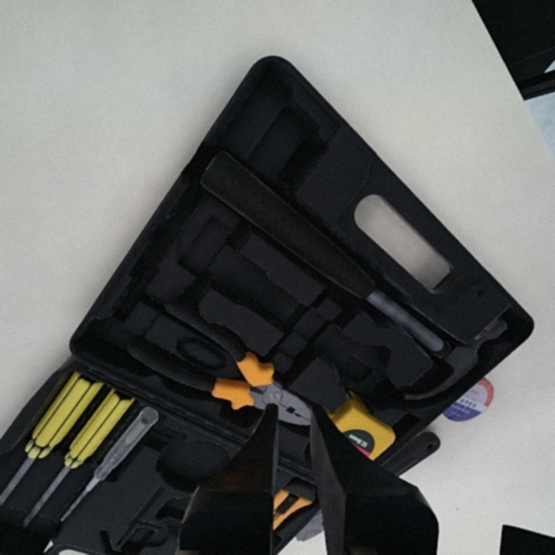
The yellow screwdriver near (75,388) sits 19 cm from the camera.
From where the picture was taken, the surface at (267,62) is about 13 cm away.
The distance of the clear handled screwdriver near (139,429) from the surface at (267,62) is about 26 cm.
In this image, the depth of the clear handled screwdriver near (139,429) is roughly 21 cm.
Of the pliers near (263,386) and the surface at (116,192), the camera is farther from the pliers near (263,386).
